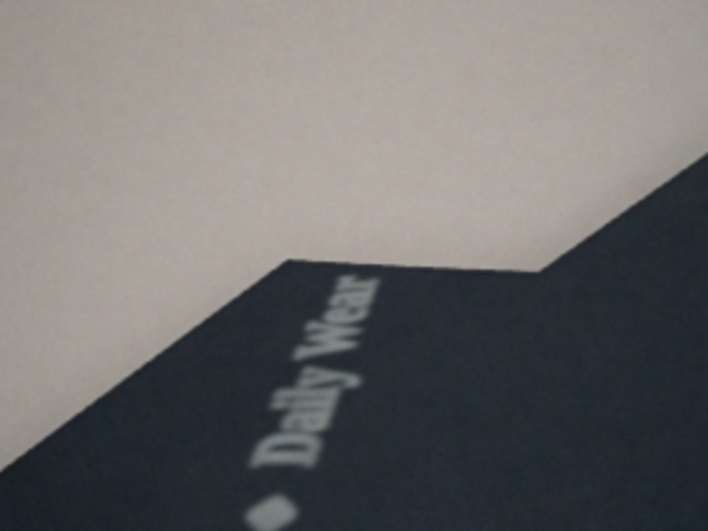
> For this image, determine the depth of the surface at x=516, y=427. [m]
about 0.132 metres
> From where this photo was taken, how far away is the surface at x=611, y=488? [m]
about 0.121 metres
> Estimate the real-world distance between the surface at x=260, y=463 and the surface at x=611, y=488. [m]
about 0.039 metres
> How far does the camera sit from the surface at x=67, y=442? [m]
about 0.147 metres
